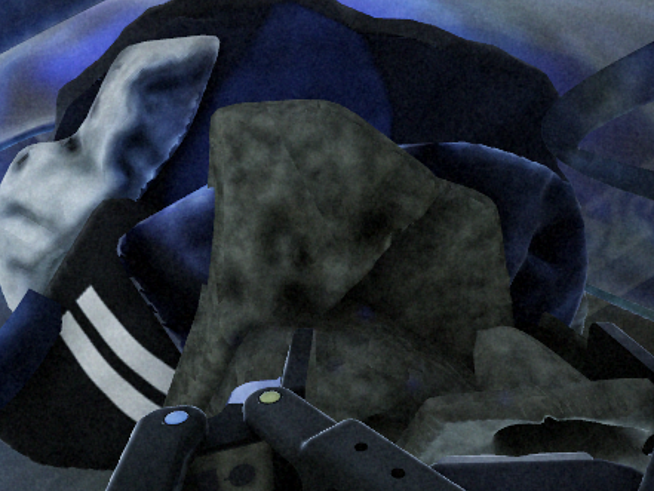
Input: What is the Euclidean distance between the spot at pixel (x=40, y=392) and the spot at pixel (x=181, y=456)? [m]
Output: 0.209
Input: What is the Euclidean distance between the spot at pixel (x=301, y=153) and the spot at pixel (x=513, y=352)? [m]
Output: 0.096
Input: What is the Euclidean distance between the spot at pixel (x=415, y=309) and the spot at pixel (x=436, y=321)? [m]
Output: 0.013
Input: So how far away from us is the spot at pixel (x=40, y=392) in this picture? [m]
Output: 0.265
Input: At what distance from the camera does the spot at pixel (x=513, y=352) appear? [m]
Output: 0.140
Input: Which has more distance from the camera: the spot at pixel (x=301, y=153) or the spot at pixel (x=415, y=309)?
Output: spot at pixel (x=415, y=309)
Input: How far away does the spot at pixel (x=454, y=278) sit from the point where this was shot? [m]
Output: 0.228
